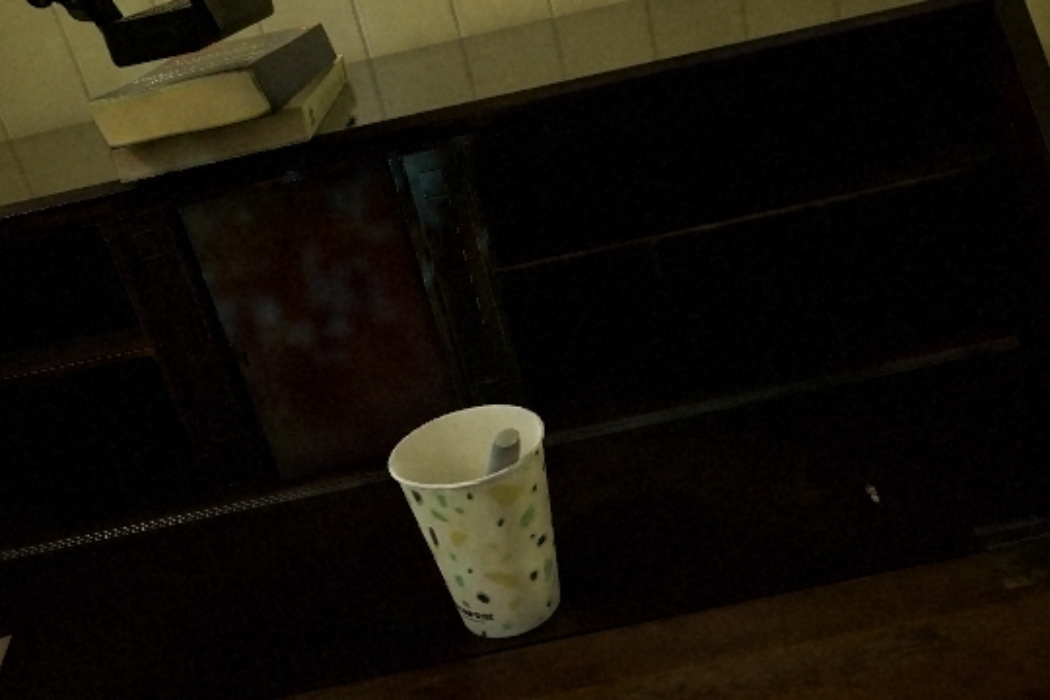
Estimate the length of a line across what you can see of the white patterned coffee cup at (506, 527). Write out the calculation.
Actual size ≈ 13.0 cm
Endpoints: (449, 414), (550, 614)
Size in pixels = √((550 − 449)² + (614 − 414)²) = 224 px
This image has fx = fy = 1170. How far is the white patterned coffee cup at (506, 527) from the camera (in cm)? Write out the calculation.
Distance from the camera = focal length × actual size / size in pixels = 1170 × 13.0 / 224 = 67.9 cm
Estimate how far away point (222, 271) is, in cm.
80.5
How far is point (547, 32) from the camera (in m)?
0.942
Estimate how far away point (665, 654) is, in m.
0.631
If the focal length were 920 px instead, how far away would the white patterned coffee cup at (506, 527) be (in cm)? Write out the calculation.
Distance from the camera = focal length × actual size / size in pixels = 920 × 13.0 / 224 = 53.4 cm
